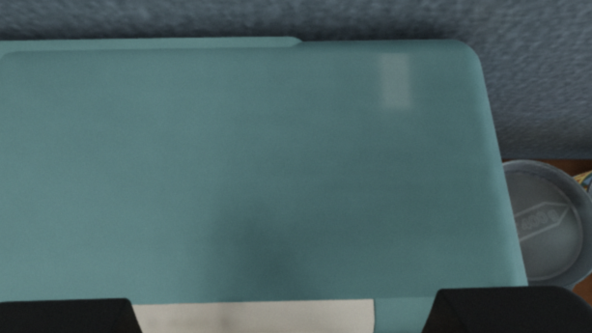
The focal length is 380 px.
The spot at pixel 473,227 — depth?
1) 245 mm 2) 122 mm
2
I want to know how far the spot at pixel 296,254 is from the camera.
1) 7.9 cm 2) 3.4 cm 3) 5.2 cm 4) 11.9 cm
4
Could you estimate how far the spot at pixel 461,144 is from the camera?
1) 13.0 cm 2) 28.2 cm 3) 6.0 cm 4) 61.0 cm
1
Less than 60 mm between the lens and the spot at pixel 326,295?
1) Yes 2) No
2
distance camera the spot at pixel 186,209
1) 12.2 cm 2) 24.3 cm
1
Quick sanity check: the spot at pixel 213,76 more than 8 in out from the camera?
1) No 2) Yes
1
